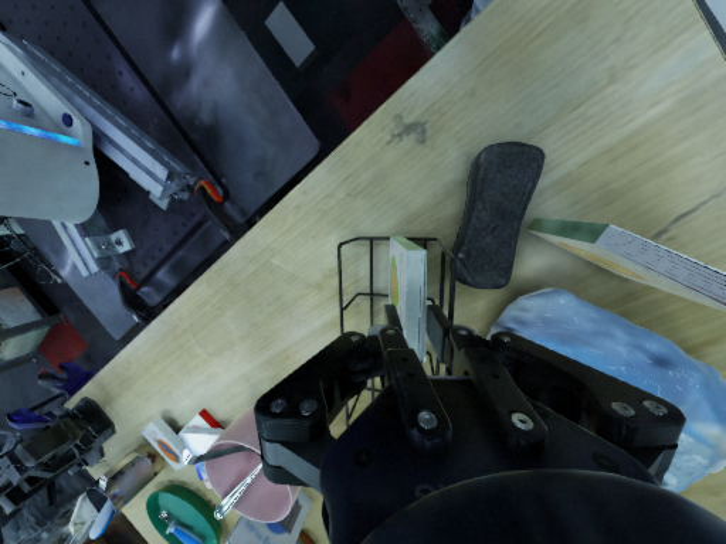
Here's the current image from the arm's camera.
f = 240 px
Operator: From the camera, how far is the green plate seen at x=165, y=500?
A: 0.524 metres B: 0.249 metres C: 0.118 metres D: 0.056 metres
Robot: A
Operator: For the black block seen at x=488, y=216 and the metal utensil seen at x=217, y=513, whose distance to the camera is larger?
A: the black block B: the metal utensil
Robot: B
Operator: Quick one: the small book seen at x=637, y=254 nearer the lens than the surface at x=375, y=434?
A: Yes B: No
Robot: B
